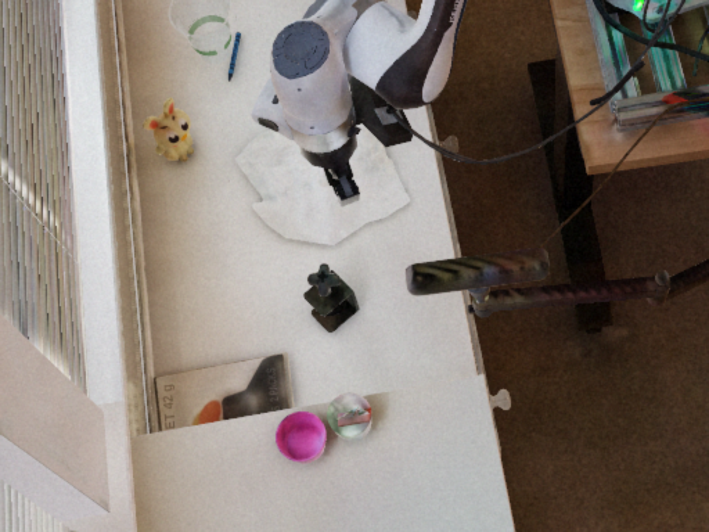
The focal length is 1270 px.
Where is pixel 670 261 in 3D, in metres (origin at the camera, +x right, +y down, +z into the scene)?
(0.666, -0.010, 2.678)

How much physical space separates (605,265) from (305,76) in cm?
139.1

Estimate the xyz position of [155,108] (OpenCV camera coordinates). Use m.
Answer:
(-0.305, -0.241, 1.953)

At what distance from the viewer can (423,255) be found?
1.803 metres

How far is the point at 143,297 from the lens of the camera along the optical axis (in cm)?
181.4

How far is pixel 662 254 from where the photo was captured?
2.686 m

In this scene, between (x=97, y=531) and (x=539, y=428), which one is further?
(x=539, y=428)

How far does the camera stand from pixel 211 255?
184.2cm

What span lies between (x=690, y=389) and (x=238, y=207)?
3.758ft

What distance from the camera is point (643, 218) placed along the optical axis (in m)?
2.724

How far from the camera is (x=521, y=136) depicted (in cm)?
283.7

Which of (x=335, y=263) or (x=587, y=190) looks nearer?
(x=335, y=263)

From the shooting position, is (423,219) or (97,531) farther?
(423,219)

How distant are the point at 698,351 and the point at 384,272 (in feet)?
3.427

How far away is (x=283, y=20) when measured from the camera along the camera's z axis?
6.530ft

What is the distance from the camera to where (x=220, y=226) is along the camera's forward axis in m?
1.859

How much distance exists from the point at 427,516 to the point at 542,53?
1.701 metres

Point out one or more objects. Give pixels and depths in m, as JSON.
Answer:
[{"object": "black clamp", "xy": [335, 308], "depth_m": 1.740}, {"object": "magenta cup", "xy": [295, 441], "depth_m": 1.486}, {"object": "yellow bunny toy", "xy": [168, 133], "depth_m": 1.825}]
